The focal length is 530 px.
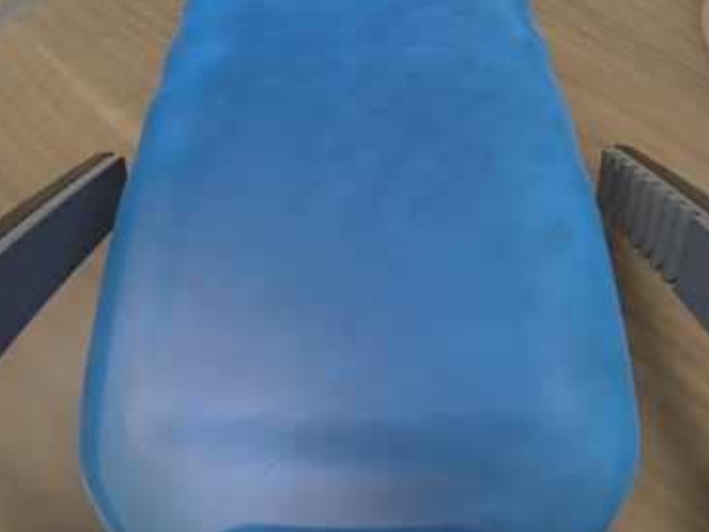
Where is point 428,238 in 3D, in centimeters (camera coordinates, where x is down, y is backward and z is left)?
(-0.4, -7.7, -1.1)

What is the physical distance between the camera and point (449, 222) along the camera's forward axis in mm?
79

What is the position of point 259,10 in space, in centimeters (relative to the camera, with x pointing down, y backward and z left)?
(-5.5, -10.3, 2.1)

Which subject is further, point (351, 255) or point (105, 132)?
point (105, 132)

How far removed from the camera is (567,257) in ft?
0.246

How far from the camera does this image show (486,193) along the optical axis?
0.081 metres

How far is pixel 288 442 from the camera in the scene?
0.065 meters

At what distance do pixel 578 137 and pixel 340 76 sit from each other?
0.211ft

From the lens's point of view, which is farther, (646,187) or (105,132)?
(105,132)

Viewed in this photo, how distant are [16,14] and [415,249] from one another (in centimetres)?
18.2

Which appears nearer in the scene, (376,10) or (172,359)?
(172,359)

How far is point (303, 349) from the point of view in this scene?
0.231ft

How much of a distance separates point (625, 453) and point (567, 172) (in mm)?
46

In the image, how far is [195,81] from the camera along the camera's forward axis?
9.3 cm

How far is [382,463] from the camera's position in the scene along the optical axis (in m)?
0.063

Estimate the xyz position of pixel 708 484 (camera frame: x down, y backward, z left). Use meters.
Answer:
(0.044, -0.082, -0.070)

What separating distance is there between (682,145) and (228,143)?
0.114 meters

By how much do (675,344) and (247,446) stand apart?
0.285 feet

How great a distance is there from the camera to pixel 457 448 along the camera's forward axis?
0.209 ft

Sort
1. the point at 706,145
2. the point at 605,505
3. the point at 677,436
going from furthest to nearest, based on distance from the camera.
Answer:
the point at 706,145
the point at 677,436
the point at 605,505

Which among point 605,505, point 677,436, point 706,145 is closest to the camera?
point 605,505

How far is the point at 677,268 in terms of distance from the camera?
6.8cm
